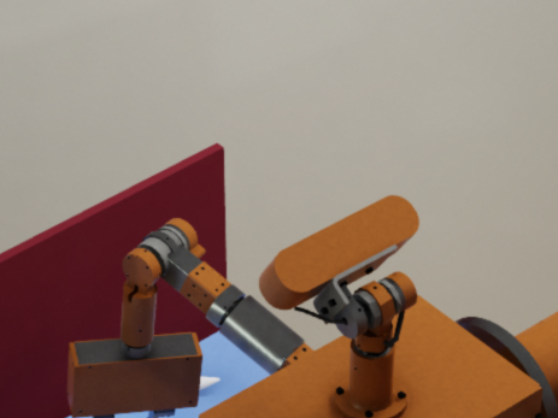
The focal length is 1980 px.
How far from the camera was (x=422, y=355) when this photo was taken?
1.850 metres

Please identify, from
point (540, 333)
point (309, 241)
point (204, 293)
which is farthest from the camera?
point (204, 293)

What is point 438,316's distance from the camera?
1.895 m

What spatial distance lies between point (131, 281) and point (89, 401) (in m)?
0.179

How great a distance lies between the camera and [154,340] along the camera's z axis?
7.944 feet

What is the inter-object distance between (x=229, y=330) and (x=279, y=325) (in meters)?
0.058

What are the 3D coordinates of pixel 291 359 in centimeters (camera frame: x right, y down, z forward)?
(1.4, 17.4, 228.4)

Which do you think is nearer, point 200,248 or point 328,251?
point 328,251

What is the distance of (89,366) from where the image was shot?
2377mm

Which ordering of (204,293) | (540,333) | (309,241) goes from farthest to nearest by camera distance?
1. (204,293)
2. (540,333)
3. (309,241)

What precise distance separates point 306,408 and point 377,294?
14.5cm

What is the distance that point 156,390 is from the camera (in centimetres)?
242.8

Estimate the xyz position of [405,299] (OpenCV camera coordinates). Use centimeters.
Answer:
(11.0, 7.9, 173.0)

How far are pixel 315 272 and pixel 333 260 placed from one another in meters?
0.022

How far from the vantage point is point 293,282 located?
1690mm

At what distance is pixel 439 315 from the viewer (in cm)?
189.6

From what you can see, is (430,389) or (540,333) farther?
(540,333)

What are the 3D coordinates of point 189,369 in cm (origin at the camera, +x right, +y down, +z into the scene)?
(-10.9, 19.6, 241.8)

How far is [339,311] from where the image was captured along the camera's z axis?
170.9 cm

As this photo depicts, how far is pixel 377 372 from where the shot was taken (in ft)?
5.759

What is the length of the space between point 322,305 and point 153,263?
0.612 metres

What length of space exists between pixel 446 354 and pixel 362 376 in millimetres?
123

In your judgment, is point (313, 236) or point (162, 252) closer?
point (313, 236)
